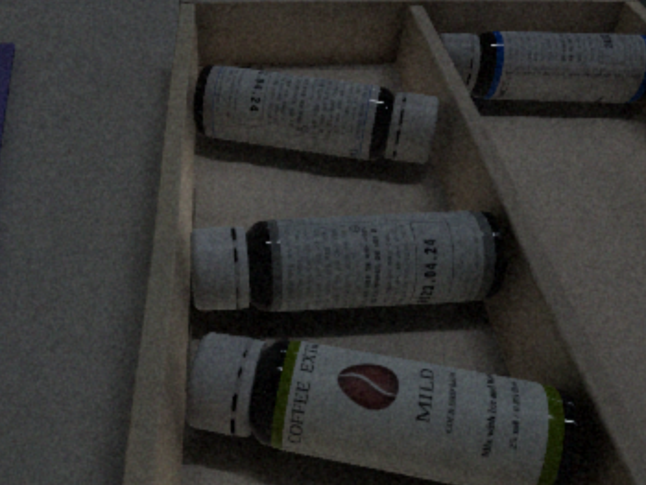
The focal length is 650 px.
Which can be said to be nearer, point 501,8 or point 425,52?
point 425,52

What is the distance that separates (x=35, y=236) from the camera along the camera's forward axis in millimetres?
188

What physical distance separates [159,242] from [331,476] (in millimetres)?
67

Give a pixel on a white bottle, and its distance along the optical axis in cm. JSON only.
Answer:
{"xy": [504, 65], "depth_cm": 24.4}

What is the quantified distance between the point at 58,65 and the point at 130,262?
0.406ft

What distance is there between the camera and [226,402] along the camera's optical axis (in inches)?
5.07

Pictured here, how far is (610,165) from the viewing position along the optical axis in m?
0.235

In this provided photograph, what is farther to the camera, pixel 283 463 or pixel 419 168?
pixel 419 168

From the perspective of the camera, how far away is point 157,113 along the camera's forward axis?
0.243 meters

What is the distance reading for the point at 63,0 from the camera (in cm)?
30.8

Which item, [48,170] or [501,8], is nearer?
[48,170]

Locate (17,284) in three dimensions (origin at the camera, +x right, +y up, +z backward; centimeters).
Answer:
(-8.6, -1.2, -17.4)

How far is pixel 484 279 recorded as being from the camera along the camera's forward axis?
16.6 cm

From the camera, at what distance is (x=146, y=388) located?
12.2cm

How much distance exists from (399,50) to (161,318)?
0.577 ft

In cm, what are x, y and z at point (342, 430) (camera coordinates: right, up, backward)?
(0.4, -3.7, -12.7)

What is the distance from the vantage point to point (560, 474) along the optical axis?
125 millimetres

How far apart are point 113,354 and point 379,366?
7.0cm
